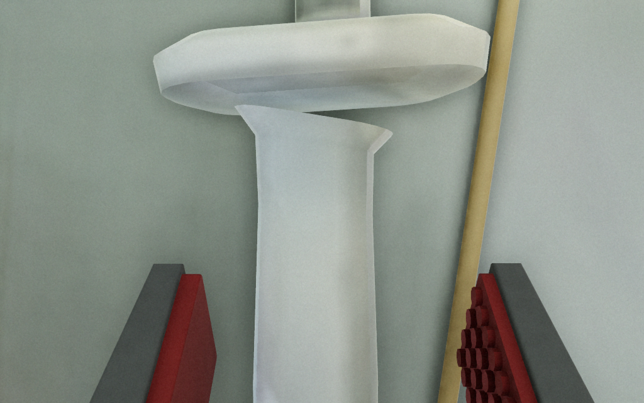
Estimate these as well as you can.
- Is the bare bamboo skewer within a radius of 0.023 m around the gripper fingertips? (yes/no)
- no
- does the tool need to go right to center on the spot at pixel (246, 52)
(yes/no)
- no
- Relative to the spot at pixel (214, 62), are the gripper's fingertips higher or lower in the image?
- In the image, the gripper's fingertips appear lower than the spot at pixel (214, 62).
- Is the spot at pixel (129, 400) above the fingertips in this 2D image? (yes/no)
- No.
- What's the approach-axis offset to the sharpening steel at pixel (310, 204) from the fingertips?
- About 0.009 m, forward only.
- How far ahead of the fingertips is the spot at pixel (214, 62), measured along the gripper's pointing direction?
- The spot at pixel (214, 62): 0.024 m.
